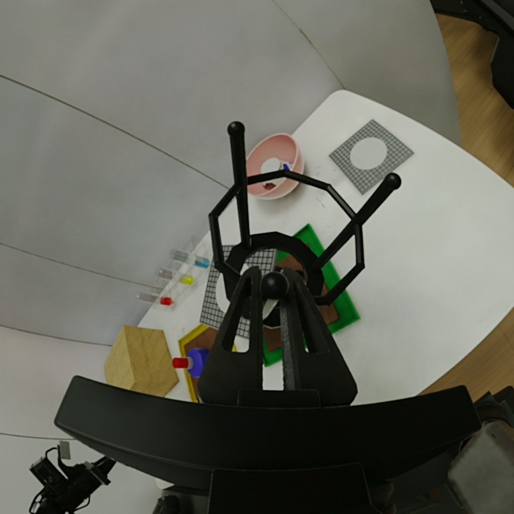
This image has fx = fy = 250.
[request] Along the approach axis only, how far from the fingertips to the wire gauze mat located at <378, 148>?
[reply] 345 mm
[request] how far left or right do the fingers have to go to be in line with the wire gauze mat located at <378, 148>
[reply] 210 mm to the right
